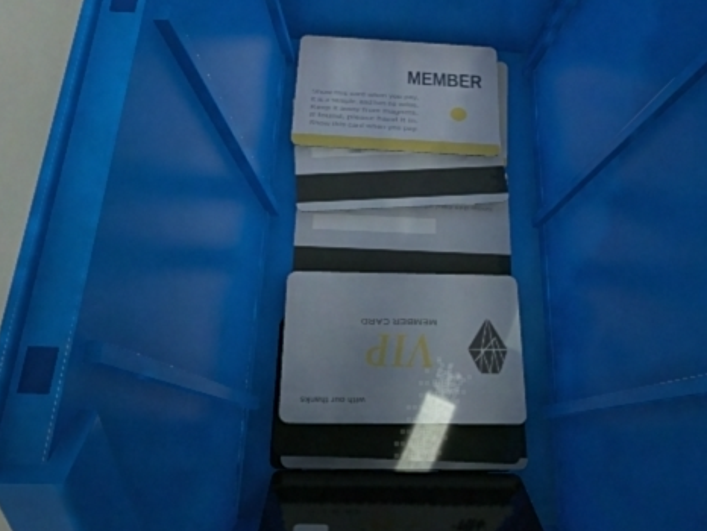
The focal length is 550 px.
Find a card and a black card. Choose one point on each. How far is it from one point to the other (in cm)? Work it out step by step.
Card: pixel (421, 343), depth ≈ 20.0 cm
Black card: pixel (325, 522), depth ≈ 16.7 cm
Gap across the image ≈ 5.9 cm
Depth gap = 20.0 - 16.7 = 3.3 cm
Distance = √(gap across the image² + depth gap²) = √(5.9² + 3.3²) = 6.8 cm
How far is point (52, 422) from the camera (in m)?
0.092
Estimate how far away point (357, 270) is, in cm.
21.5
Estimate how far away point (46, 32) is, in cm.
24.7
